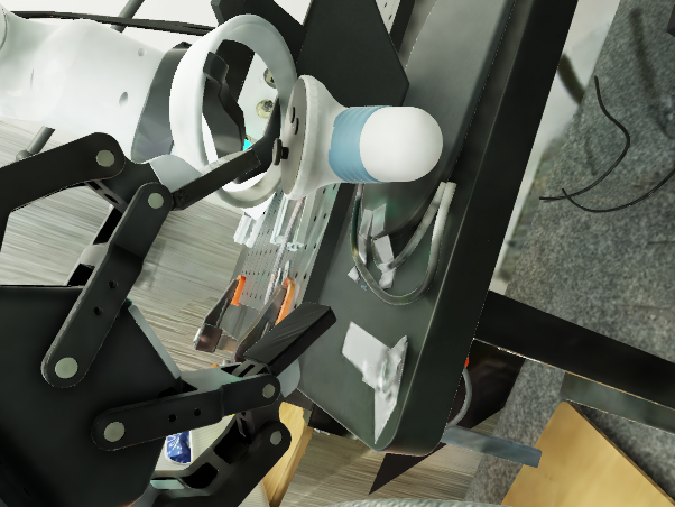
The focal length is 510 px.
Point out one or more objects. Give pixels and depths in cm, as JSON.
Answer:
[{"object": "hand controller", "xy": [327, 139], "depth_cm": 25.0}]

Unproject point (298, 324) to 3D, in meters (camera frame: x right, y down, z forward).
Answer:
(-0.016, 0.030, 0.213)

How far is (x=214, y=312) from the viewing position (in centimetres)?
62.2

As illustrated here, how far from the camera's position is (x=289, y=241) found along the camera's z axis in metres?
0.441

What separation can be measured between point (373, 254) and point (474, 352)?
0.968 metres

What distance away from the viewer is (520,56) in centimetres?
25.6

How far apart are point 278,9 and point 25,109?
30.7cm

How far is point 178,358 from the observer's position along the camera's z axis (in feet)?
3.307

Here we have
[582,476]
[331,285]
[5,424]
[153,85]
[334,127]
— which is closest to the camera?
[5,424]

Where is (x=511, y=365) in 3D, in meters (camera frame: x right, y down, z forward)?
(0.416, 0.268, 1.247)

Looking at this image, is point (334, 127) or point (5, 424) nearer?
point (5, 424)

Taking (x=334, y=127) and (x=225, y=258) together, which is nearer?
(x=334, y=127)

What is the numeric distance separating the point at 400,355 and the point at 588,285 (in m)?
1.063

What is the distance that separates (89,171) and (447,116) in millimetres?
197

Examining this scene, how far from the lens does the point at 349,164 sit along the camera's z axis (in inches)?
9.55

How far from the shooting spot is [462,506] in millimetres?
282

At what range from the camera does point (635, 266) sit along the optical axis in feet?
3.546

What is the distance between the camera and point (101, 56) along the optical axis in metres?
0.449
